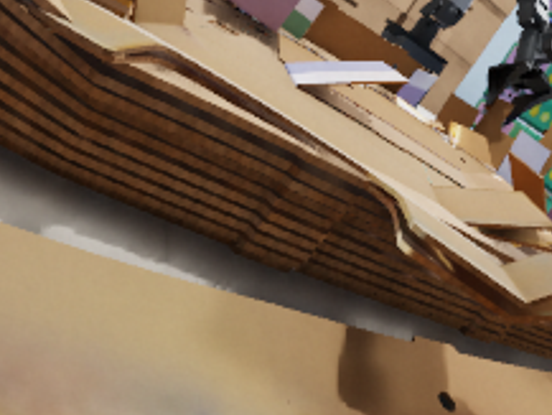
- the flat brown sheet at <169, 8> depth estimate (metres): 0.329
- camera-to-surface at <97, 337> distance (metres): 0.130
- proximity winner the unfolded cardboard box at <329, 72> vs the surface at <464, 115>: unfolded cardboard box at <329, 72>
- distance from the flat brown sheet at <169, 8> to the unfolded cardboard box at <329, 72> (metres): 0.166
- lens-to-surface at <268, 16> distance (metres): 0.526
- direct distance the surface at <464, 115>–the surface at <395, 87> (metres): 0.154
- additional distance the surface at <395, 87> beyond the surface at <57, 131> (metres): 0.748
- Euclidean distance the surface at <268, 16> to the surface at <26, 92> (metres): 0.409
